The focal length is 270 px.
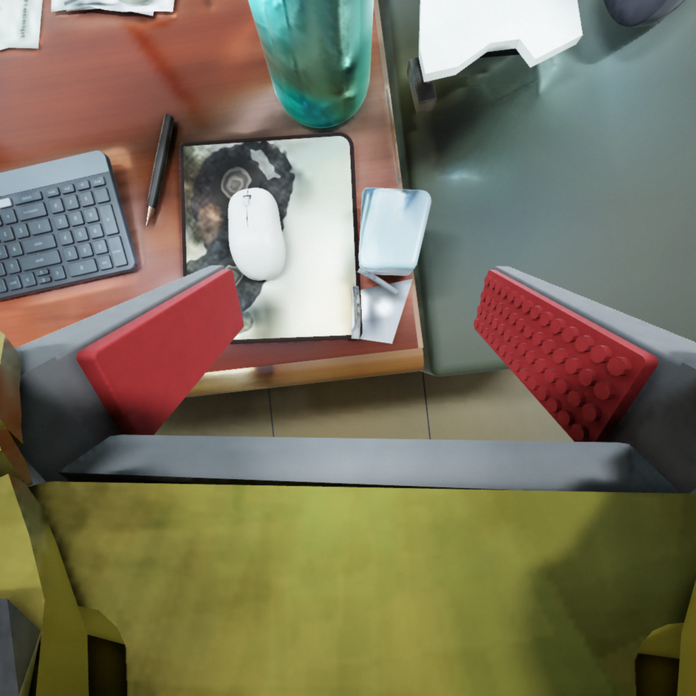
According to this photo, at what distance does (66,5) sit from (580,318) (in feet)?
2.046

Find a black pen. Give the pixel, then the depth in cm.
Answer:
(168, 119), 31.6 cm

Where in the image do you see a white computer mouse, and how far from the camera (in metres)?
(263, 249), 0.288 metres

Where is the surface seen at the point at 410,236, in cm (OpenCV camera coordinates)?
(6.4, -11.4, 27.7)

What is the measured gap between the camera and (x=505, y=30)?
1.026 ft

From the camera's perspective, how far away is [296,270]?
1.042 feet

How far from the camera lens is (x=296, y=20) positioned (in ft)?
0.708

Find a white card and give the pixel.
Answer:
(378,305)

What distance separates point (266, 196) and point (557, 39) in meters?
0.384

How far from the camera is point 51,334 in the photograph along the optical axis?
0.152ft

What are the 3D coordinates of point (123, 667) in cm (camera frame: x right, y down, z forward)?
(-1.4, 2.0, 1.7)

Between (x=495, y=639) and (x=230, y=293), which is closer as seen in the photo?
(x=495, y=639)

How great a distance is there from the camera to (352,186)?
316mm

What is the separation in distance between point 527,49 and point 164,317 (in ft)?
1.610

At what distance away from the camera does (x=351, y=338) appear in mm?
315

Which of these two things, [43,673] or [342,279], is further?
[342,279]

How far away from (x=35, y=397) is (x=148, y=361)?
0.69 inches

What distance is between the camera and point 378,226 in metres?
0.277

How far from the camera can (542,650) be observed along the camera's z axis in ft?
0.046

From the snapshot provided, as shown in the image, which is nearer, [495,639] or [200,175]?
[495,639]
